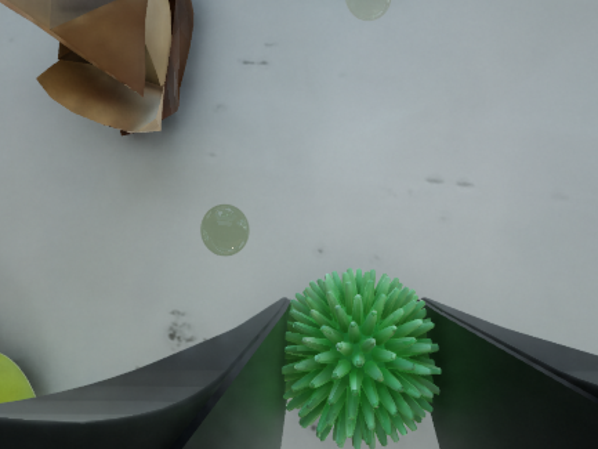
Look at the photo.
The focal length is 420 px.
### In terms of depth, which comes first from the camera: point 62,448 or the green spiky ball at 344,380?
point 62,448

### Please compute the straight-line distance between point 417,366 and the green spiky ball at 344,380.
approx. 1.5 cm

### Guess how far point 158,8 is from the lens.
approx. 13.8 cm

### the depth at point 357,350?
approx. 8.7 cm

